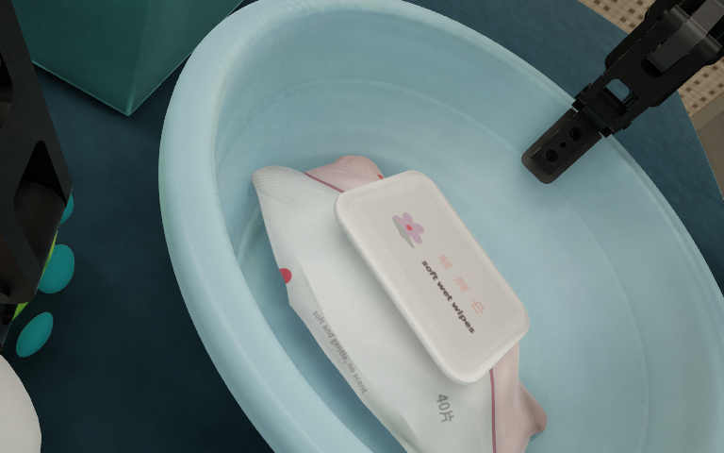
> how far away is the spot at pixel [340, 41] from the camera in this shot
about 0.258 m
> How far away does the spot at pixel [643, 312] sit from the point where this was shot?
about 0.274 m
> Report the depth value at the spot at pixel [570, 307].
about 0.301 m
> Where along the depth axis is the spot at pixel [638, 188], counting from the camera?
about 0.287 m
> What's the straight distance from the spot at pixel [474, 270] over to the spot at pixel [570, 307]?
about 0.084 m
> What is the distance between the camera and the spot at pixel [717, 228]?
about 0.531 m
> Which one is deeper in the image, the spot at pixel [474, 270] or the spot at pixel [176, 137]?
the spot at pixel [474, 270]
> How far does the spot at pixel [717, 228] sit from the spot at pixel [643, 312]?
about 0.328 m
